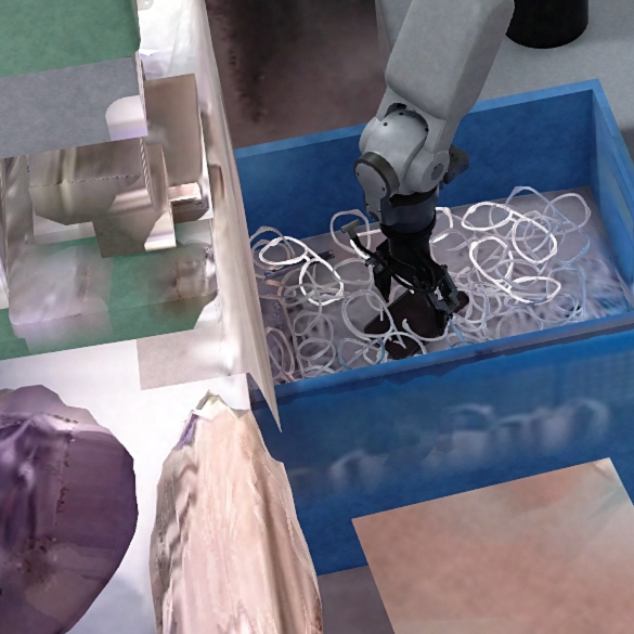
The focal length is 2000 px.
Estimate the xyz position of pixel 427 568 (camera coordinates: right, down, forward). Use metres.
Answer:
(0.111, 0.253, 2.024)

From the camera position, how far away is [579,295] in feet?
8.432

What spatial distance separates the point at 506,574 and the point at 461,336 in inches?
19.92

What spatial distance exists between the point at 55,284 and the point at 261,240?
72.2 centimetres

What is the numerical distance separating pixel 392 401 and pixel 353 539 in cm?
28.9

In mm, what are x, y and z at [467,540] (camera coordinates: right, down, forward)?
(153, 227, 2041)

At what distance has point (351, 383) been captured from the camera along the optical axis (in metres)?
2.350

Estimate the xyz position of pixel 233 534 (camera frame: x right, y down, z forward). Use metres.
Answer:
(-0.072, 0.187, 1.720)

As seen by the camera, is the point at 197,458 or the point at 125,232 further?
the point at 125,232

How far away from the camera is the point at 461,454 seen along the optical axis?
2.507 metres

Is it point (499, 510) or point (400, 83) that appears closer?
point (499, 510)

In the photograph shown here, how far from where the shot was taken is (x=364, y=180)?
7.483 feet

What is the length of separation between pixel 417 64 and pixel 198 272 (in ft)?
1.437

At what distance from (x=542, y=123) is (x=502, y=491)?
2.403 feet

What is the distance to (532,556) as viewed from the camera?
2.022m

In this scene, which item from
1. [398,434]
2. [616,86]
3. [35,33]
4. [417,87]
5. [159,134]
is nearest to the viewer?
[35,33]

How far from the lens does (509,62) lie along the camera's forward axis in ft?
9.483

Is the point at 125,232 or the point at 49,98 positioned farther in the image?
the point at 125,232

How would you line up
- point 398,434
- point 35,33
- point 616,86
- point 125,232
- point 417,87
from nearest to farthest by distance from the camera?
point 35,33
point 125,232
point 417,87
point 398,434
point 616,86

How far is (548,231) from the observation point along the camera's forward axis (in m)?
2.581

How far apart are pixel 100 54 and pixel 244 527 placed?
0.427 m

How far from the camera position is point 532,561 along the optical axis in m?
2.017

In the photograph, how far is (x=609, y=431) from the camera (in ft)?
8.307
